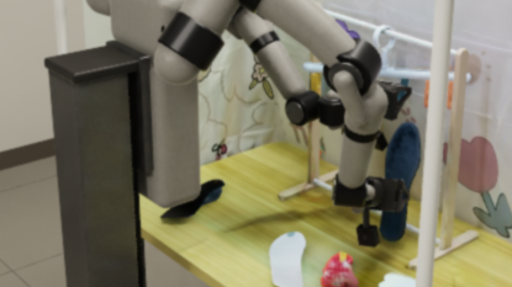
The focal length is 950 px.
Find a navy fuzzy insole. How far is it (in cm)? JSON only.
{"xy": [405, 155], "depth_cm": 203.2}
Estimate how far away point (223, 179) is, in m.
2.336
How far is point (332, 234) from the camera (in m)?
2.099
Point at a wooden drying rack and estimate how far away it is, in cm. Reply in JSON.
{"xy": [460, 73], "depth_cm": 189.3}
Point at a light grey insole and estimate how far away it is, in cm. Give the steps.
Pixel: (281, 276)
Edges: (270, 261), (301, 262)
Apparent size = sqrt((301 - 270)**2 + (262 - 261)**2) = 31 px
True size ~ 6.4 cm
Depth = focal length * true size / apparent size = 950 * 6.4 / 31 = 196.1 cm
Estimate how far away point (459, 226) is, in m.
2.159
